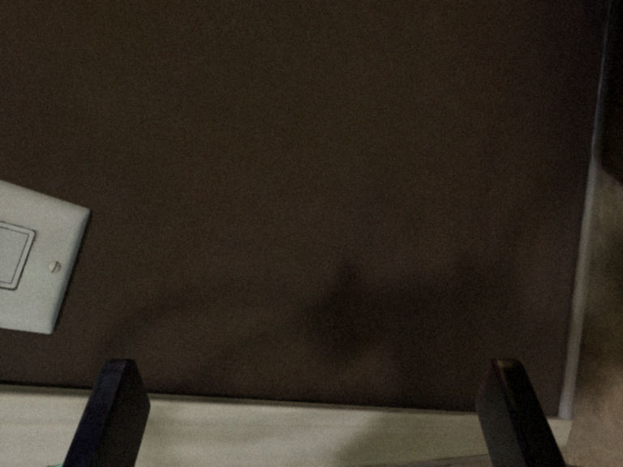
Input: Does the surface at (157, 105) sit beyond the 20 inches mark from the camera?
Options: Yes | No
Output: No
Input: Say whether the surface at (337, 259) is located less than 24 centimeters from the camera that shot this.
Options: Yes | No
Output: No
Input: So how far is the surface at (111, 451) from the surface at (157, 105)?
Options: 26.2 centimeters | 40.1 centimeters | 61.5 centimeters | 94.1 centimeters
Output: 26.2 centimeters
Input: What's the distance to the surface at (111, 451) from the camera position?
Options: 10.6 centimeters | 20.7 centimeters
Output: 10.6 centimeters
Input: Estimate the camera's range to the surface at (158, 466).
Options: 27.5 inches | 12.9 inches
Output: 12.9 inches
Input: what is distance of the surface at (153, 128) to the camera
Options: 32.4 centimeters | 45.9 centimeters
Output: 32.4 centimeters
